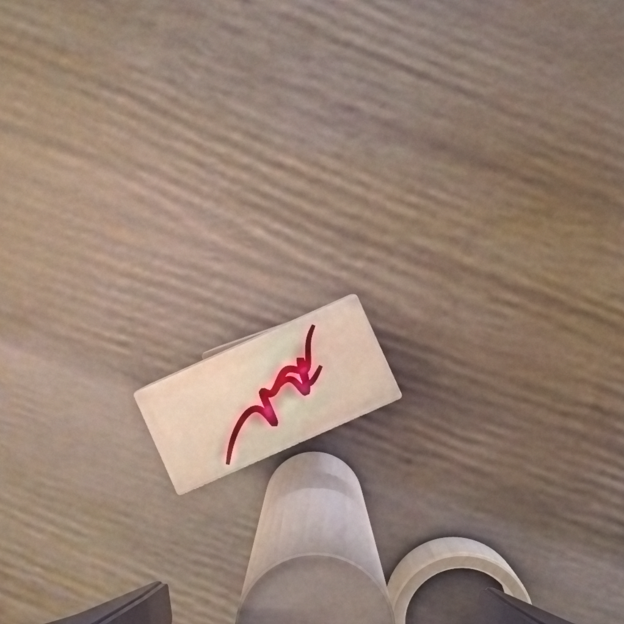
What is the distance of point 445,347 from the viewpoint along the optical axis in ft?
0.746

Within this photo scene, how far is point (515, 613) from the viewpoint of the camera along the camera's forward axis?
124 mm

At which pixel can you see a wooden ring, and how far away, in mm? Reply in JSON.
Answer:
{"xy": [458, 552], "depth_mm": 214}

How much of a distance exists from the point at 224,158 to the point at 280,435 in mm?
92

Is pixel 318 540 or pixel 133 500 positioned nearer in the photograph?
pixel 318 540

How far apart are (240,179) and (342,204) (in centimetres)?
3.2

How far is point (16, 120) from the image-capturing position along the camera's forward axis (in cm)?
22.7

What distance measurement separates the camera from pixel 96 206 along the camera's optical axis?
22.7 centimetres

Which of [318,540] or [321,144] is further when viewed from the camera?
[321,144]

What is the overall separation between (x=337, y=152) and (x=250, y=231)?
36 mm

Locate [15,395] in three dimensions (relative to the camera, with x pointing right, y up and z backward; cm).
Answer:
(-9.2, -2.6, -22.8)

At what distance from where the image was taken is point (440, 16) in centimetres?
22.6

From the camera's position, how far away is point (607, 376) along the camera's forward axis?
227mm

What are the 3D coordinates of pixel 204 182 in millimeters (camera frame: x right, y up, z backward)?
(-33, 40, -227)

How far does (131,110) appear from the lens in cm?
22.7

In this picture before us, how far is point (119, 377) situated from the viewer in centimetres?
22.8

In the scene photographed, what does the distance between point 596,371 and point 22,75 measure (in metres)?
0.199

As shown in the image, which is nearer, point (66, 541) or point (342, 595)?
point (342, 595)

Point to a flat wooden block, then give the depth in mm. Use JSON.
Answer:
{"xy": [228, 411], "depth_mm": 181}
